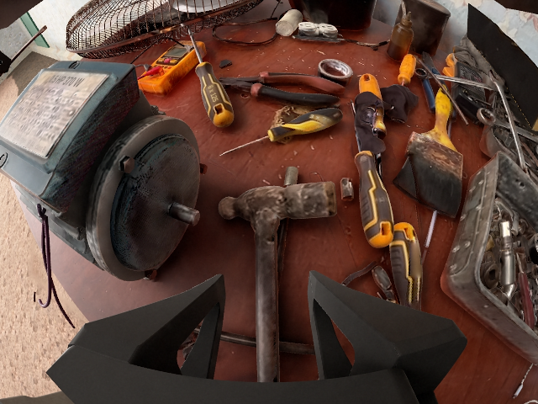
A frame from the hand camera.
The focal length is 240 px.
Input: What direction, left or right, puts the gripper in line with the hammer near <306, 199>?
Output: right
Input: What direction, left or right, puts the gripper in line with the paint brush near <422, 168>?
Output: right
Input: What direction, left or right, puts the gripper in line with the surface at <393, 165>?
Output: right
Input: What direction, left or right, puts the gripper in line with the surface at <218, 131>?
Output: left
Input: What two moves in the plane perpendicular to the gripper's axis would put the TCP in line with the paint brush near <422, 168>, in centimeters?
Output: right 15.8 centimeters, up 4.3 centimeters
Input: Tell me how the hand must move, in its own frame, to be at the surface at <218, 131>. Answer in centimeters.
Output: left 5.3 centimeters, up 7.2 centimeters, forward 16.1 centimeters
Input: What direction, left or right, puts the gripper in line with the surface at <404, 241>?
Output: right
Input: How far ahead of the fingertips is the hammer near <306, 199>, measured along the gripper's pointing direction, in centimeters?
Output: 7.2 centimeters
